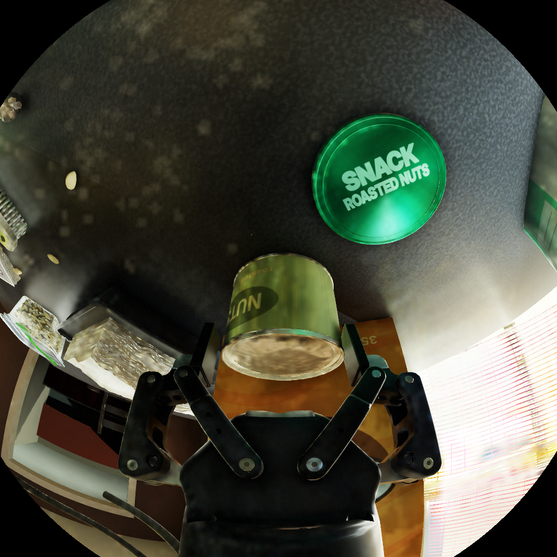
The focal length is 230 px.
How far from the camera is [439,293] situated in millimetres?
192

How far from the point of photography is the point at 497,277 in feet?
0.56

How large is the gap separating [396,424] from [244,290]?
0.415ft

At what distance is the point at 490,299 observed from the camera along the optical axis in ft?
0.66

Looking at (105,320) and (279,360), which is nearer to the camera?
(279,360)

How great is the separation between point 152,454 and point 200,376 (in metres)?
0.05

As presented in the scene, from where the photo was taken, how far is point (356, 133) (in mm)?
93

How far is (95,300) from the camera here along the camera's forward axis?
0.16 meters

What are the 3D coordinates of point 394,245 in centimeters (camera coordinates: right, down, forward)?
(8.7, -2.5, 15.2)

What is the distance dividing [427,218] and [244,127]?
0.413ft

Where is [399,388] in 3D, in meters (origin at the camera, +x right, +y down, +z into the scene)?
(0.062, 0.056, 0.094)

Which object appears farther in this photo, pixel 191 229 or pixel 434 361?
pixel 434 361

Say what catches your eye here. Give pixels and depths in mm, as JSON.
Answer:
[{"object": "tin", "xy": [295, 306], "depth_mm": 129}, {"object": "green lid", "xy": [389, 181], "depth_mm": 110}]

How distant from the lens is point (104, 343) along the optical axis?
0.17 metres

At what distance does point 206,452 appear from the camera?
7.0 cm

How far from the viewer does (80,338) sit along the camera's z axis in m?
0.21

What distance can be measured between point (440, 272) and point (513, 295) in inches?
7.52

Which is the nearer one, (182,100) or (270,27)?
(270,27)
